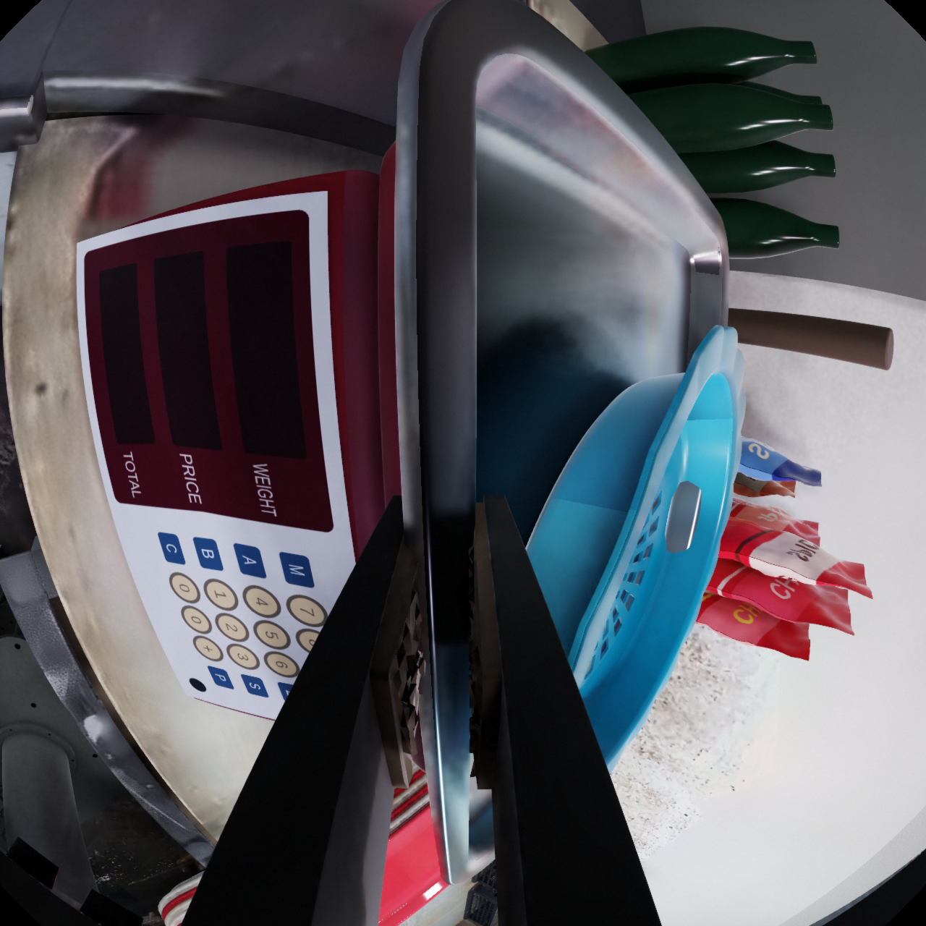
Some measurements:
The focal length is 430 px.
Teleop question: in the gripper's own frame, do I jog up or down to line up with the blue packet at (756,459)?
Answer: It's down.
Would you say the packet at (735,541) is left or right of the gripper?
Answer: Right, no doubt.
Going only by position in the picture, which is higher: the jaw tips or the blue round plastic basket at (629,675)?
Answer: The jaw tips are higher in the picture.
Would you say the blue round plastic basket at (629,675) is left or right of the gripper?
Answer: Right, no doubt.
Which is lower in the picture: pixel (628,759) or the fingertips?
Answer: Pixel (628,759) is lower in the picture.
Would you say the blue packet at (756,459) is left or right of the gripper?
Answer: Right, no doubt.
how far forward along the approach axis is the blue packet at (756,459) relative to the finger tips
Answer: Around 10.8 inches forward.
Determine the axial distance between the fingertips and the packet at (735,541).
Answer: Roughly 10.7 inches ahead of the tips.
